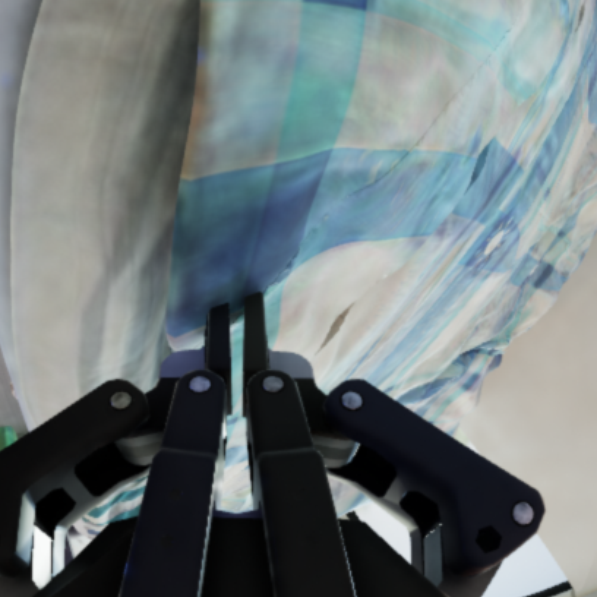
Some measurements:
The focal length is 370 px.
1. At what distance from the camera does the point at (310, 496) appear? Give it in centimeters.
Depth: 5.8 cm.
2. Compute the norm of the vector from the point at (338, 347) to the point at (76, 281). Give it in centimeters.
About 17.7 cm, straight-line.
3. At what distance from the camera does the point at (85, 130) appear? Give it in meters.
About 0.081 m from the camera.
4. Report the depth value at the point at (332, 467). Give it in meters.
Roughly 0.091 m from the viewpoint.
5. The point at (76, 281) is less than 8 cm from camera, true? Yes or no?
No.
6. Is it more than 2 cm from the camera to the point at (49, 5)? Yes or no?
Yes.
